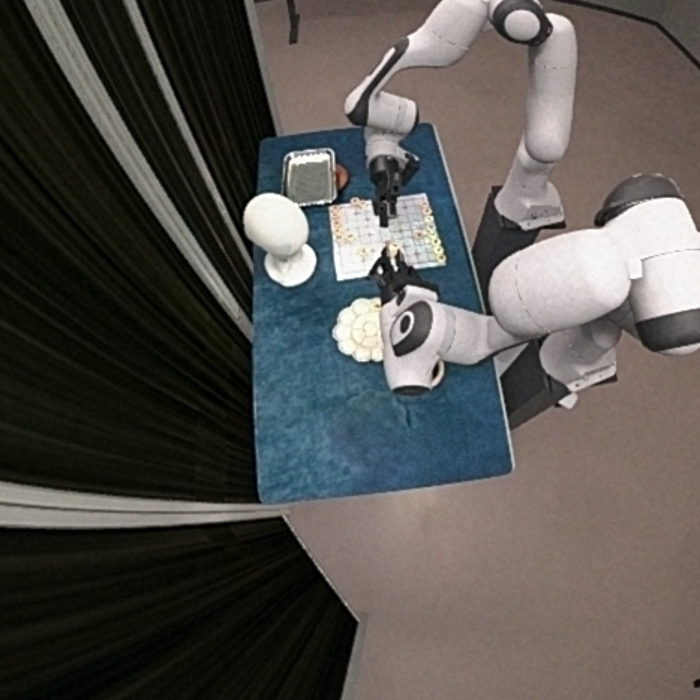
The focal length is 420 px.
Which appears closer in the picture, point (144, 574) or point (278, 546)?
point (144, 574)

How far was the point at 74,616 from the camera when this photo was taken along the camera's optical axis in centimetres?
31.5

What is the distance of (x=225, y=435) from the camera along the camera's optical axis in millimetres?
1027

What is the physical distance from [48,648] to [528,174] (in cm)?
128.1

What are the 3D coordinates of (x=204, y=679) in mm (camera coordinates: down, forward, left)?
(446, 421, 213)

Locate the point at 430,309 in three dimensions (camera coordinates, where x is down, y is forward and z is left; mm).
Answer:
(-65, 653, -129)

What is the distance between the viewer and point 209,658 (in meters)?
0.470

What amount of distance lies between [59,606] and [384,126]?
3.486ft

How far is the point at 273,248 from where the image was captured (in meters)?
0.939

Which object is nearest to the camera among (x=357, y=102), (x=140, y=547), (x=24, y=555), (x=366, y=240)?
(x=24, y=555)

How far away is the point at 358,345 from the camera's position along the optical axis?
1030 mm

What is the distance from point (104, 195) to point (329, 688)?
1.034 metres

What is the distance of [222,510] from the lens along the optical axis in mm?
934

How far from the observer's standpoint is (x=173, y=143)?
0.854m

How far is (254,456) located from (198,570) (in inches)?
23.82

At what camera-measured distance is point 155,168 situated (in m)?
0.688

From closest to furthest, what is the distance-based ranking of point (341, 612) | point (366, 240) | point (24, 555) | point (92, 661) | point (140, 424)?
point (92, 661)
point (24, 555)
point (140, 424)
point (366, 240)
point (341, 612)

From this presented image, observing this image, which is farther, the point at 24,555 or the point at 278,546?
the point at 278,546

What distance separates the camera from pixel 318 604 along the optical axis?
109.9cm

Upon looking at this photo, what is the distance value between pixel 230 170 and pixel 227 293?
0.548m

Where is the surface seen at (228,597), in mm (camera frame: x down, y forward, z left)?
(468, 676, 243)

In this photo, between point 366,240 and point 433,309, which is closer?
point 433,309

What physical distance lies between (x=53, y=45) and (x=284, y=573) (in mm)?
1253
